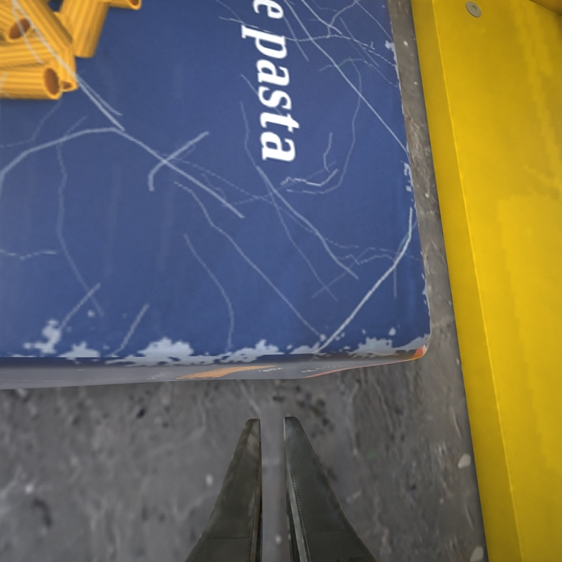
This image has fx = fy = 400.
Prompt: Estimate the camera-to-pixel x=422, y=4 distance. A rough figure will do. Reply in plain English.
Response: Pixel x=422, y=4 sits 22 centimetres from the camera.

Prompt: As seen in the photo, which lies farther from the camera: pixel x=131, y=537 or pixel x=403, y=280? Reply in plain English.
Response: Comparing pixel x=131, y=537 with pixel x=403, y=280, the object at greater depth is pixel x=131, y=537.

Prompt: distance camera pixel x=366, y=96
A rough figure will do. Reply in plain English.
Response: Looking through the camera, pixel x=366, y=96 is about 9 centimetres away.

